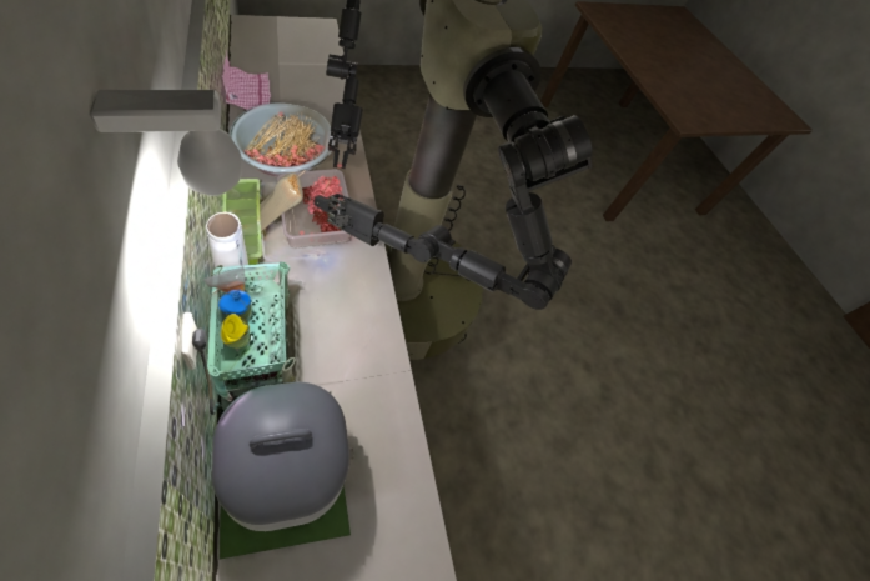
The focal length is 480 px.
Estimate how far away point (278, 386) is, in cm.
106.6
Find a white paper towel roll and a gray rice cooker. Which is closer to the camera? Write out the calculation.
White paper towel roll: pixel (220, 226), depth ≈ 122.0 cm
Gray rice cooker: pixel (306, 449), depth ≈ 96.5 cm
Comparison: 96.5 < 122.0
Closer to the camera: gray rice cooker
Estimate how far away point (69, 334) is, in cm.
49.3
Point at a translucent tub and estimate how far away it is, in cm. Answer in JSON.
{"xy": [303, 214], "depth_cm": 160.9}
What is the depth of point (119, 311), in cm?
64.4
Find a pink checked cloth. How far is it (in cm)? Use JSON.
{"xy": [252, 86], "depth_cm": 196.9}
